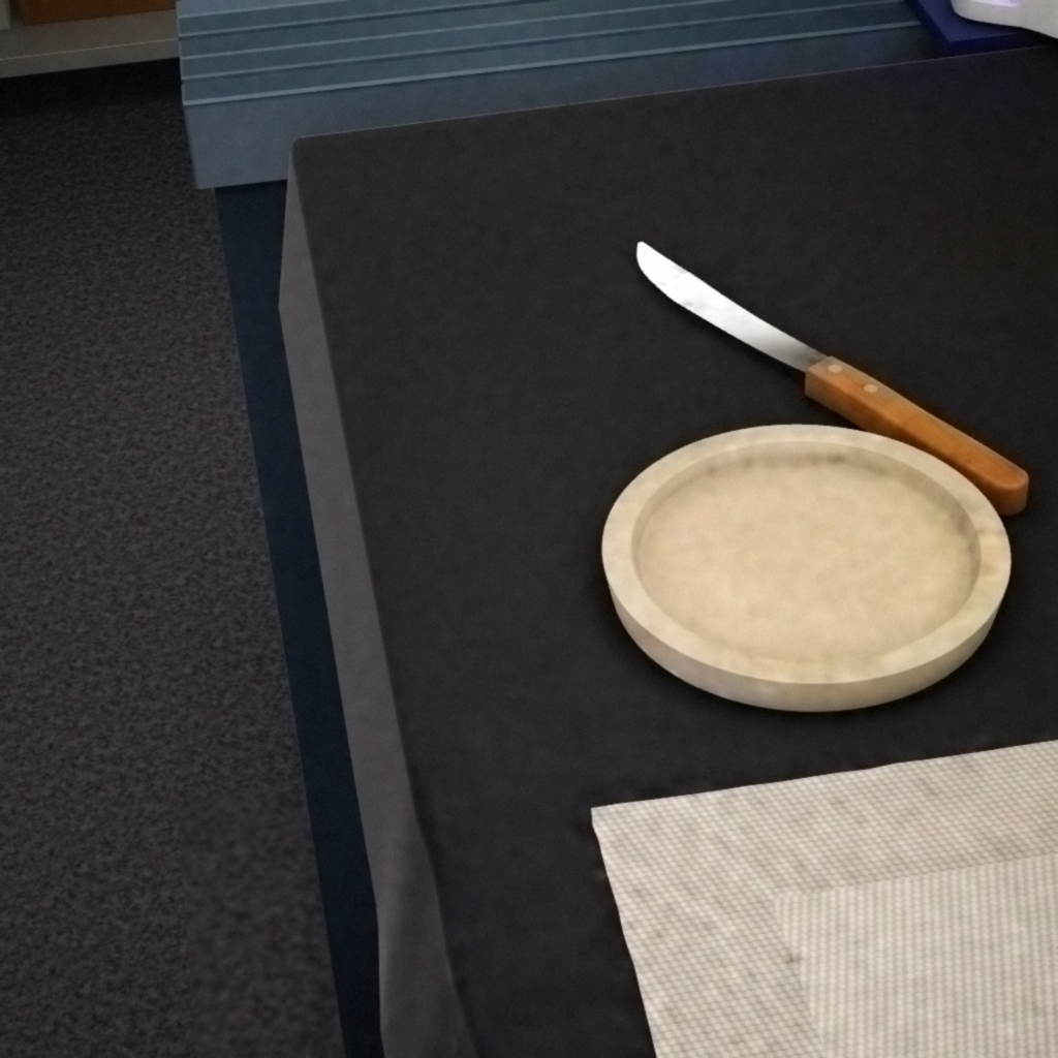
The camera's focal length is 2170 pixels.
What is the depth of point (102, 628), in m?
1.944
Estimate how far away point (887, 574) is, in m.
0.686
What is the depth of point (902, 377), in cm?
78.3
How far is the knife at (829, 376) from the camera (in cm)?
78.5
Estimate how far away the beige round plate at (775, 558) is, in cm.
67.3
